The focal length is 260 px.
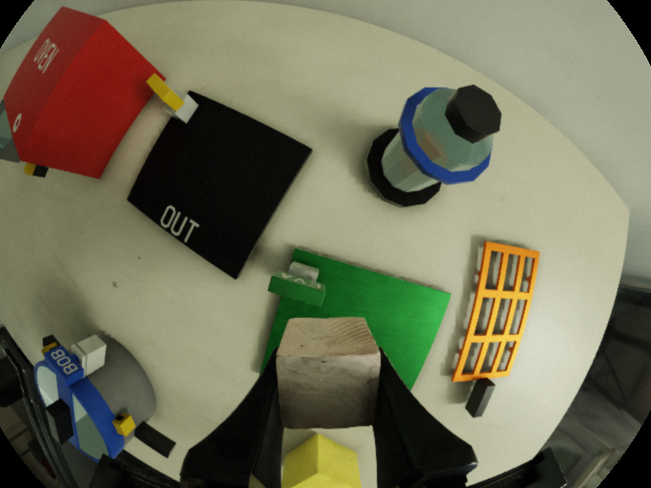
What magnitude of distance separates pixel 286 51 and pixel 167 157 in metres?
0.164

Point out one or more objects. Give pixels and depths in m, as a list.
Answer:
- oven [69,123]: 0.131 m
- lid [89,412]: 0.124 m
- small wooden cube [337,377]: 0.088 m
- flask [432,140]: 0.113 m
- yellow tag [165,93]: 0.152 m
- pot [106,358]: 0.187 m

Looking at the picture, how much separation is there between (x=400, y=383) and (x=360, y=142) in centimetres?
19.7

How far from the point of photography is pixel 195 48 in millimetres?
210

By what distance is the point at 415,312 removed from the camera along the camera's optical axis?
21.7 cm

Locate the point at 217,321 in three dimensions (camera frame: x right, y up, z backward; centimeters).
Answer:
(-10.3, -7.4, -22.4)

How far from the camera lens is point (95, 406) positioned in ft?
0.441

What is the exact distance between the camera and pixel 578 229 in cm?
22.6

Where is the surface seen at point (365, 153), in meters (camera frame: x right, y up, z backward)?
(0.037, 0.081, -0.219)

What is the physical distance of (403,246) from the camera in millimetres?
223

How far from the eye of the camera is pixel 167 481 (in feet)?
0.889

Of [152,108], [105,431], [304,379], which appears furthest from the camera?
[152,108]

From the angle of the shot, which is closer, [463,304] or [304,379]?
[304,379]

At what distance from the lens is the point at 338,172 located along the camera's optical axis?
21.9 centimetres

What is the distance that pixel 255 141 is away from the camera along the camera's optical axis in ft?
0.684

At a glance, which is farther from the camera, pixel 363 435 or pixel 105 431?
pixel 363 435

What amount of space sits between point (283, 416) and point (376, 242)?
0.540 ft

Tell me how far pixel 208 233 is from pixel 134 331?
15.8 cm
